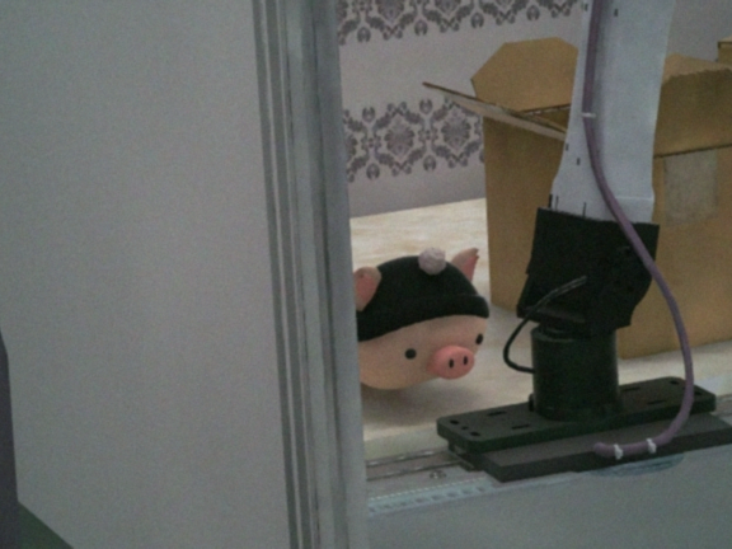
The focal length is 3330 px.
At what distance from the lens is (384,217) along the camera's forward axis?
319.1 centimetres

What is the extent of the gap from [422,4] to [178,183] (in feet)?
3.465

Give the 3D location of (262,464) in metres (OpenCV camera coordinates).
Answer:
(-0.065, 0.120, 2.101)

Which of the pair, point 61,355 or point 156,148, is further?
point 61,355

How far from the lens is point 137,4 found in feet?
7.197

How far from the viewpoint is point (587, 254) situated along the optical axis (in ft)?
7.778

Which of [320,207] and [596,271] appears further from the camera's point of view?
[596,271]

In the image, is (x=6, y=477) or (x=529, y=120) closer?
(x=6, y=477)

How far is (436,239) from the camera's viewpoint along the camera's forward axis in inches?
121.59

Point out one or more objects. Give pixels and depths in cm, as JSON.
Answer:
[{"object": "plush doll", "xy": [403, 315], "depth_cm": 248.4}]

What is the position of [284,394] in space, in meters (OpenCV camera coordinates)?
(-0.050, 0.074, 2.044)

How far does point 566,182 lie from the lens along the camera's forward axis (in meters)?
2.397

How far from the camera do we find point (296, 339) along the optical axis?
6.593 feet

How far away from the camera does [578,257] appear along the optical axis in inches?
93.63

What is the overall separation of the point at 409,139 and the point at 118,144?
0.963 metres

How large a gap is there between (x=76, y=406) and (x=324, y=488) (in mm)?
464

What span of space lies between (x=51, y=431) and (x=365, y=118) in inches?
29.58

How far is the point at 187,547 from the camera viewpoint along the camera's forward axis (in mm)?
2265
